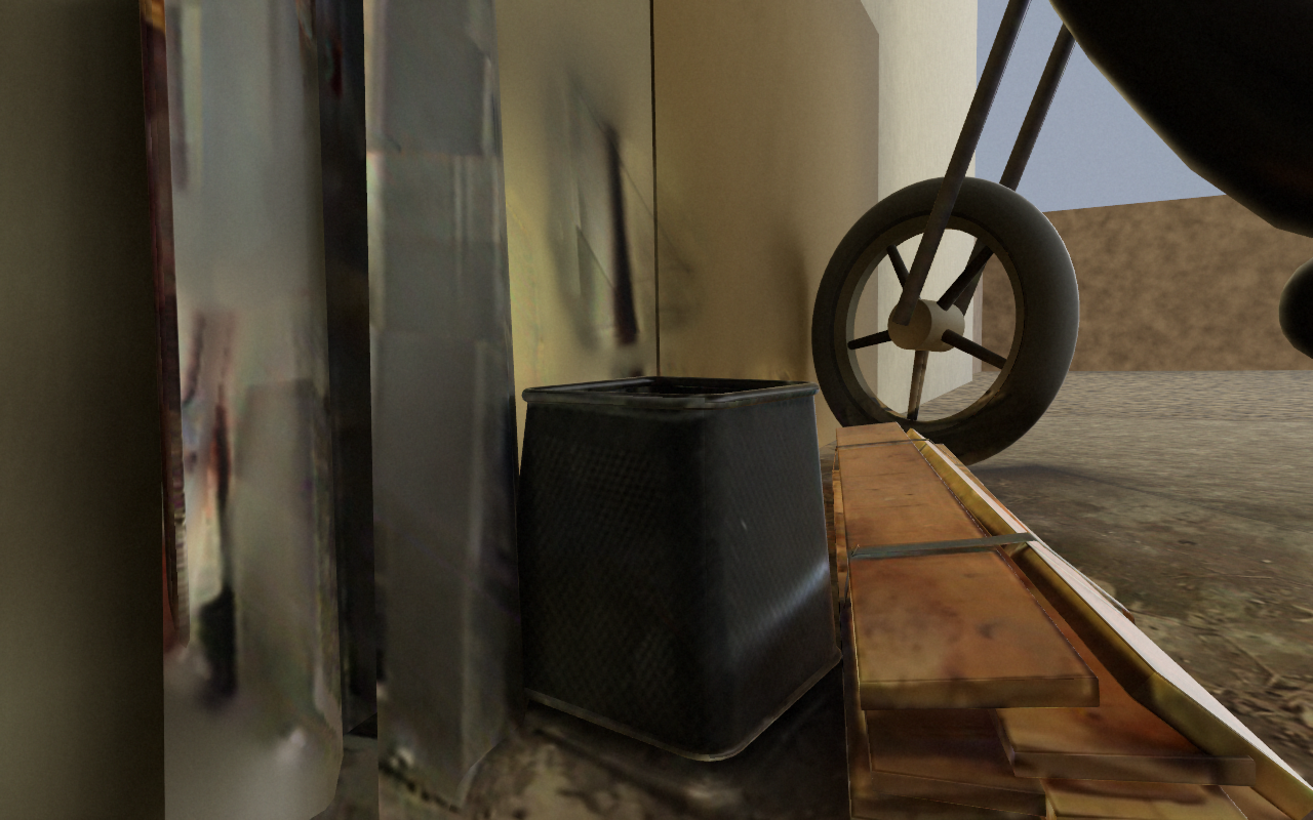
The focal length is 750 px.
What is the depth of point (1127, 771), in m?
0.31
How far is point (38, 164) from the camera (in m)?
0.37
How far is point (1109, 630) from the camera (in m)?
0.35
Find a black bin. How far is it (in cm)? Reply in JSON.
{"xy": [643, 640], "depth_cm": 41.2}
